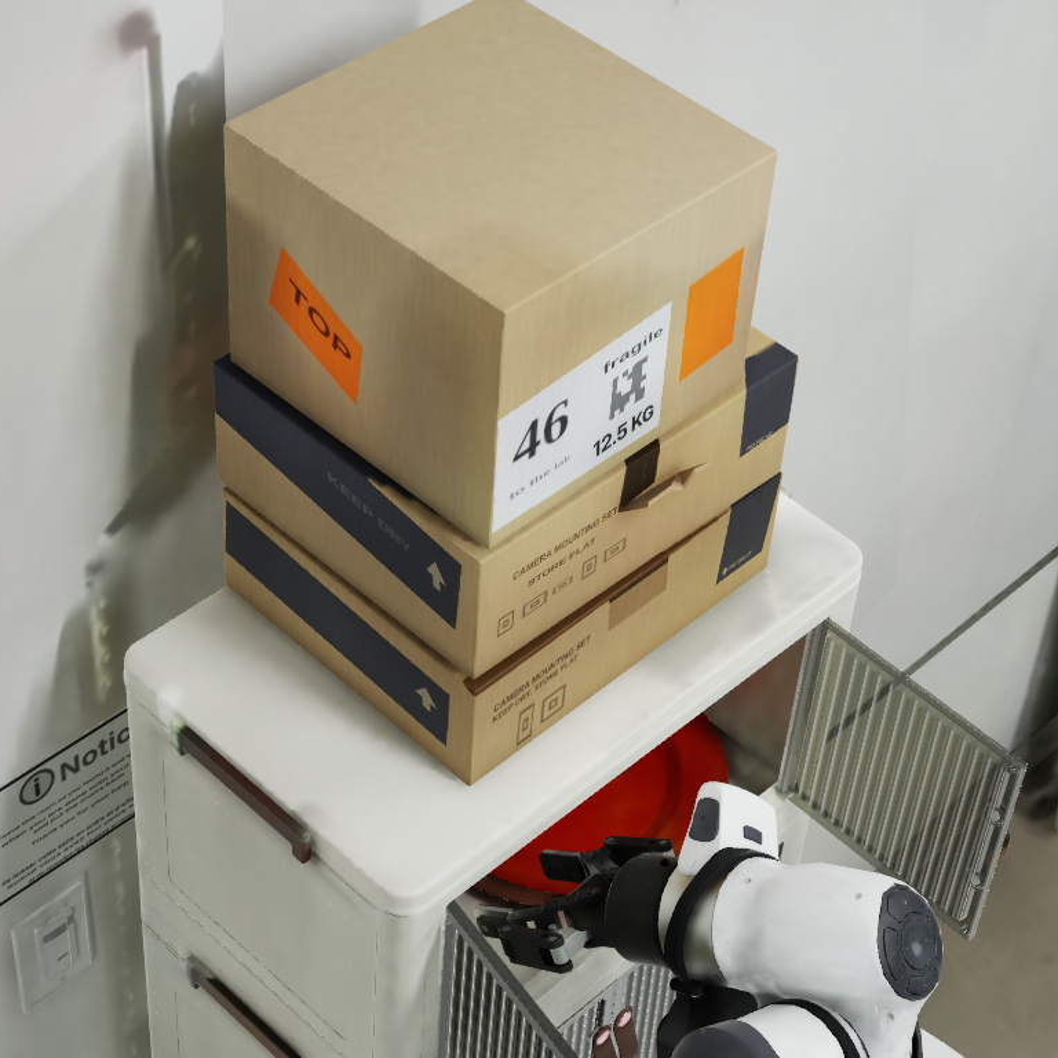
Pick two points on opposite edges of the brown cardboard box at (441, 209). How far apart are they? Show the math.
True size ~ 33.5 cm
Edge pixels: (283, 94), (706, 404)
Size in pixels = sqrt((706 - 283)**2 + (404 - 94)**2) = 524 px
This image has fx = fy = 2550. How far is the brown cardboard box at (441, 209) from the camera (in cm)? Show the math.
Distance = focal length * true size / size in pixels = 2550 * 33.5 / 524 = 163.0 cm
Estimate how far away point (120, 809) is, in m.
1.997
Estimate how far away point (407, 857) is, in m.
1.647
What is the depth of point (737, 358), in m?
1.672
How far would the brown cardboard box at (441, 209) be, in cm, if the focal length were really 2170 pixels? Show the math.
Distance = focal length * true size / size in pixels = 2170 * 33.5 / 524 = 138.7 cm
